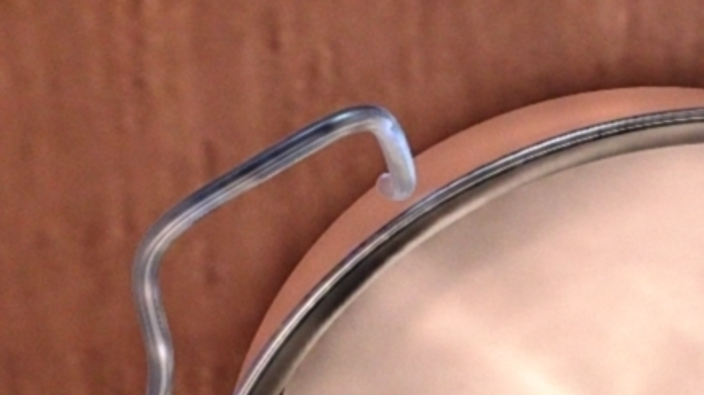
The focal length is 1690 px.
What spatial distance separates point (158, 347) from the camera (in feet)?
0.444

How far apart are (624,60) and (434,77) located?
0.020 metres

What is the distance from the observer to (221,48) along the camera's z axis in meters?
0.166

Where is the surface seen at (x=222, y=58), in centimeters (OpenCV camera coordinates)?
(-1.2, -1.3, 16.6)

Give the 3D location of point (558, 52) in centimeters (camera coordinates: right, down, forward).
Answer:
(2.1, -1.5, 17.0)

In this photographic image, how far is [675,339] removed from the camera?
0.182 metres

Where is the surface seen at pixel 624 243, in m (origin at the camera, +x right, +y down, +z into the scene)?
(0.029, 0.005, 0.178)

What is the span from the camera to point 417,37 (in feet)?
0.551

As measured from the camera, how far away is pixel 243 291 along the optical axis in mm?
175

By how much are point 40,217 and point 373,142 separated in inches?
1.32

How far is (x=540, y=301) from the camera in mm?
179

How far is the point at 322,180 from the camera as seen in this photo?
172mm

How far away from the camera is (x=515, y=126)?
0.520 ft

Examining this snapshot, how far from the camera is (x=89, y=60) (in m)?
0.165
